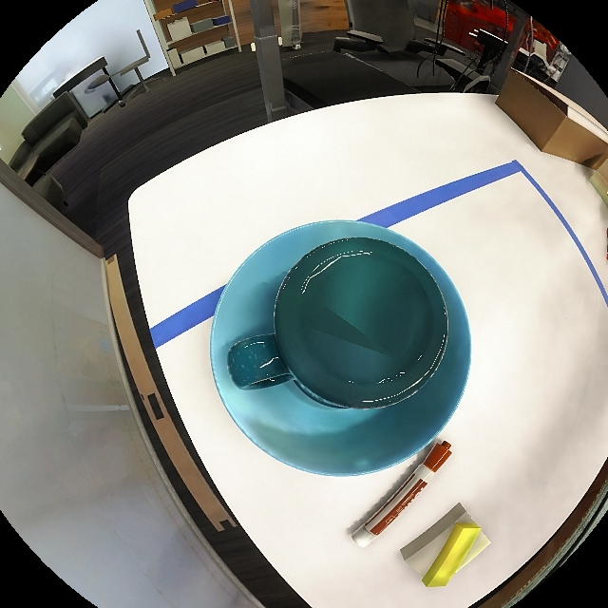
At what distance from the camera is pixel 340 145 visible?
300mm

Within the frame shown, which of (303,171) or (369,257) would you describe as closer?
(369,257)

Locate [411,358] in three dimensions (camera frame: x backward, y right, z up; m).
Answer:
(-0.116, 0.054, -0.027)

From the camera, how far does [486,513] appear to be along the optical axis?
15.0cm

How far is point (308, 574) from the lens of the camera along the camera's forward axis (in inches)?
5.75

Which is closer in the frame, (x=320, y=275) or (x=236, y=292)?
(x=320, y=275)

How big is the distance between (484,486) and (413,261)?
0.245 m

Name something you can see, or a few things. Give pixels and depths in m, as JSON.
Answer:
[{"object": "dark green mug", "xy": [359, 334], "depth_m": 0.122}, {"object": "cardboard box", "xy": [521, 116], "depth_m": 0.318}, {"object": "red brown marker", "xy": [418, 478], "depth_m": 0.162}]

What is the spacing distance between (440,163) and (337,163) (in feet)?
0.502

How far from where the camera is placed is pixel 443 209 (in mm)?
260

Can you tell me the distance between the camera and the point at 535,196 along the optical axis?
0.270 m

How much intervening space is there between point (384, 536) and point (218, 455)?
177 millimetres

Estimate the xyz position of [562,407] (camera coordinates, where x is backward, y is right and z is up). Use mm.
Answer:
(-174, 319, -127)

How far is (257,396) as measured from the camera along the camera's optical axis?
0.574 ft

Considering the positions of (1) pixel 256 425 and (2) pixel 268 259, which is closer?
(1) pixel 256 425

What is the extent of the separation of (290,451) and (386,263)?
5.02 inches

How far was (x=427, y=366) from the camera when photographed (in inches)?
4.39

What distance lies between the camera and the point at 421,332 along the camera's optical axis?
120 mm
